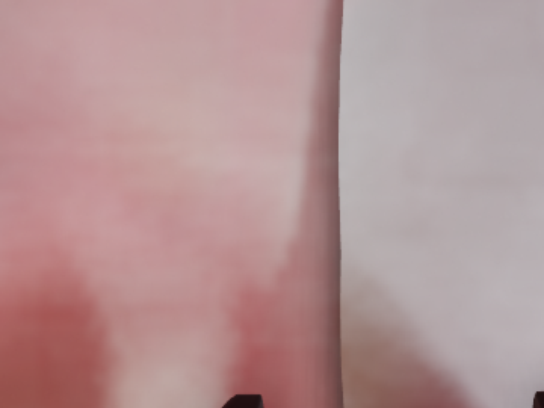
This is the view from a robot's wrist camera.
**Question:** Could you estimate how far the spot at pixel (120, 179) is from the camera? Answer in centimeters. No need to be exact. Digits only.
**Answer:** 15

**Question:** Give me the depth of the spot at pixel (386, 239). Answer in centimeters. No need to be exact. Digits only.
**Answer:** 14

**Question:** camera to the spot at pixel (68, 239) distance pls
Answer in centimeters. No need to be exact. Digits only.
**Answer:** 15

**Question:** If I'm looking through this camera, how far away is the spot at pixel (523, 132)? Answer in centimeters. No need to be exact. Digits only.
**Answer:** 14

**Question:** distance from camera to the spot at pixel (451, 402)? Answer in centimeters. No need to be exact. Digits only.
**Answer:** 13

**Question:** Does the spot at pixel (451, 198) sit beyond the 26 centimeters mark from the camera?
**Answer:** no

